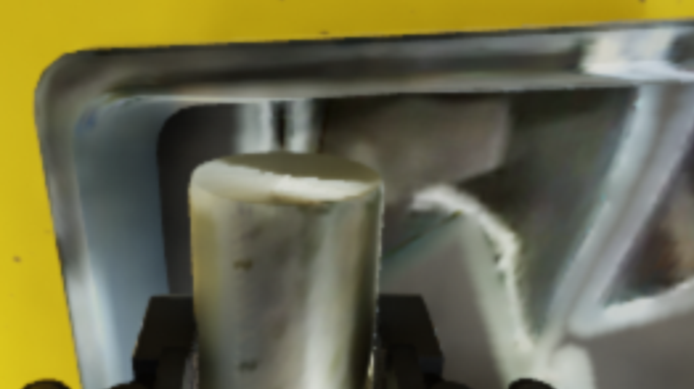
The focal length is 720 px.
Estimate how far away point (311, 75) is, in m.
0.118
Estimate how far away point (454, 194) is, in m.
0.148
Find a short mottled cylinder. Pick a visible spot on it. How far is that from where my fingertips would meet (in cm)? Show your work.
Where the fingertips would meet: at (284, 323), depth ≈ 12.7 cm
Short mottled cylinder: at (255, 308), depth ≈ 10.2 cm
Forward = object depth - fingertip depth = 10.2 - 12.7 = -2.5 cm
Right of the fingertips ≈ -0.5 cm
Down from the fingertips ≈ -0.5 cm
Distance = √(forward² + right² + down²) = √((-2.5)² + (-0.5)² + (-0.5)²) = 2.6 cm
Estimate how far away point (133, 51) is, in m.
0.117
